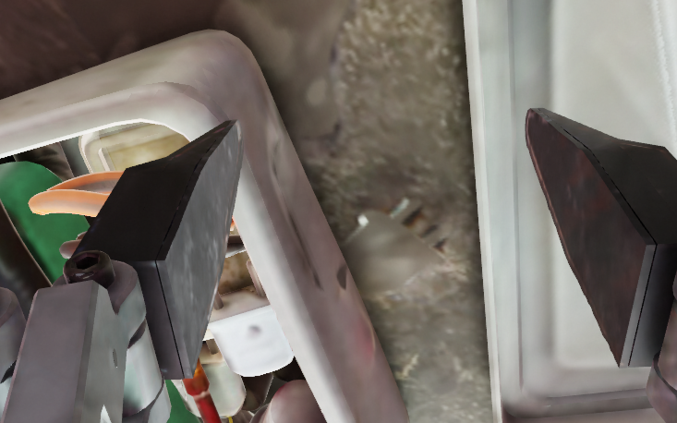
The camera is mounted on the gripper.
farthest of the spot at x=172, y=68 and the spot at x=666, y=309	the spot at x=172, y=68
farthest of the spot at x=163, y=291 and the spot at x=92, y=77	the spot at x=92, y=77
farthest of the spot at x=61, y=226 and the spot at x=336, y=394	the spot at x=61, y=226
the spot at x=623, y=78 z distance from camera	23.2 cm
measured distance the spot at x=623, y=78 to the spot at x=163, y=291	20.0 cm
